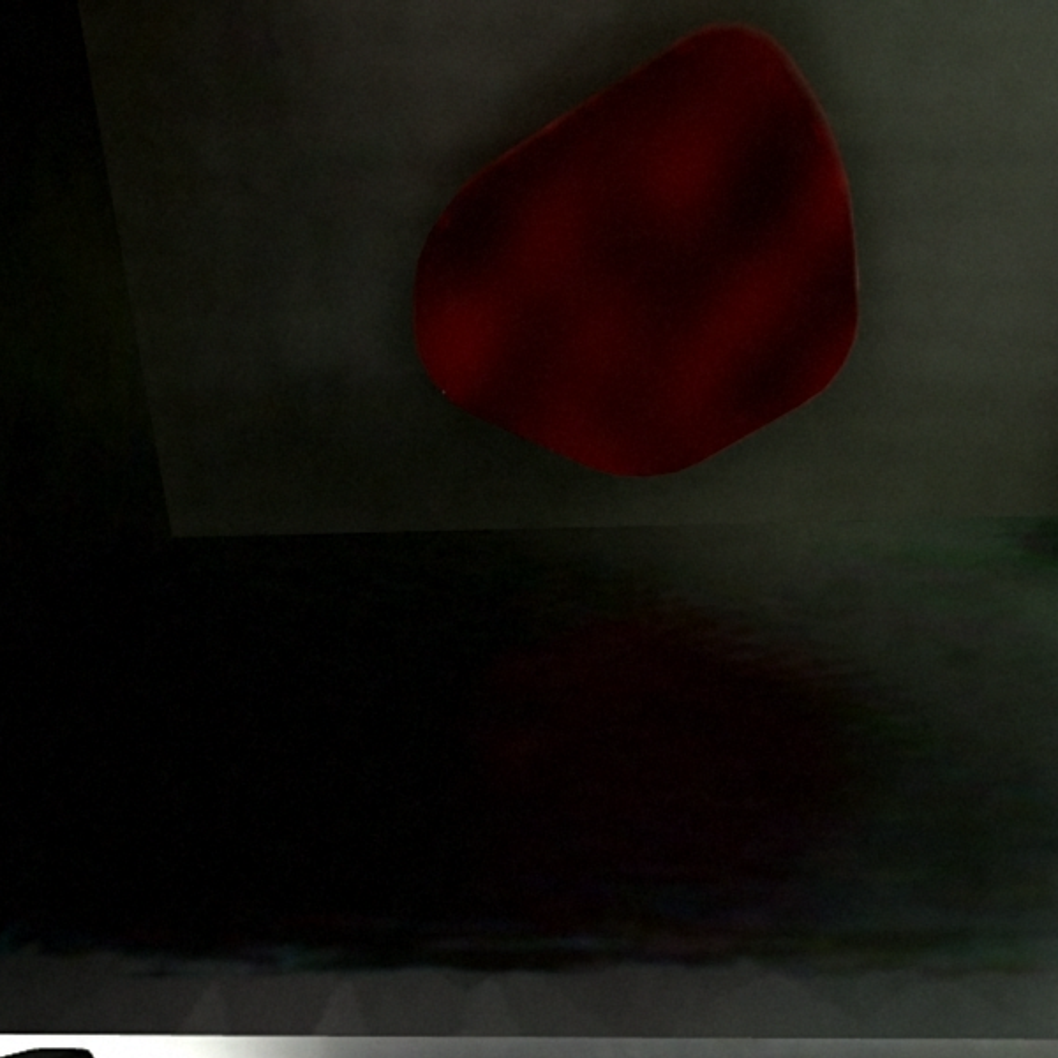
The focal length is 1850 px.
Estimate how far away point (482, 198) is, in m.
0.166
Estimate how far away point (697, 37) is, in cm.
15.8
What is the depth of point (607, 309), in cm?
17.0
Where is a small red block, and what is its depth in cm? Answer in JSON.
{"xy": [616, 302], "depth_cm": 17.0}
